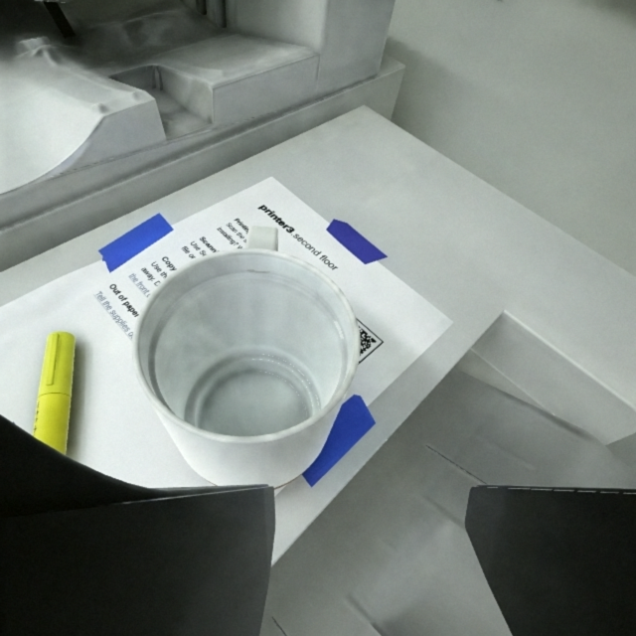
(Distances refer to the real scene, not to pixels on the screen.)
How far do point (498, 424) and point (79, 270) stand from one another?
0.361 m

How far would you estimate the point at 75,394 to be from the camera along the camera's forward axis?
25.2cm

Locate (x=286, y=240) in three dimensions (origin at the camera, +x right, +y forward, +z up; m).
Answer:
(-0.027, 0.345, 0.065)

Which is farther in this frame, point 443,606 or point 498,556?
point 443,606

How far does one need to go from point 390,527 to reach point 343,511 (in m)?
0.038

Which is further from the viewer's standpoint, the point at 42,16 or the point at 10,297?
the point at 42,16

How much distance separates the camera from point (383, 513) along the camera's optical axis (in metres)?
0.314

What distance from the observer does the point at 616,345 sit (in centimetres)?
32.7

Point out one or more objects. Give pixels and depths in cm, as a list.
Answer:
- white mug (290, 341): 23.3 cm

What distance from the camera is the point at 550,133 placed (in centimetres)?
53.3

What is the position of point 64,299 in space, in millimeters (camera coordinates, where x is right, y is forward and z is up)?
(-178, 285, 13)

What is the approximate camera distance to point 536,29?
0.484m

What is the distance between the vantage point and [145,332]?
16.0 cm

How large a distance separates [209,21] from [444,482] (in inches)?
22.26

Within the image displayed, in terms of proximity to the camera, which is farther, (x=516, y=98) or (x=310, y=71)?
(x=516, y=98)

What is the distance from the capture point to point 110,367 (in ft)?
0.867

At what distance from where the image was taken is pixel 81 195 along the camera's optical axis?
0.326m

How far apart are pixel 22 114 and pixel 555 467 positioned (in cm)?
51.3
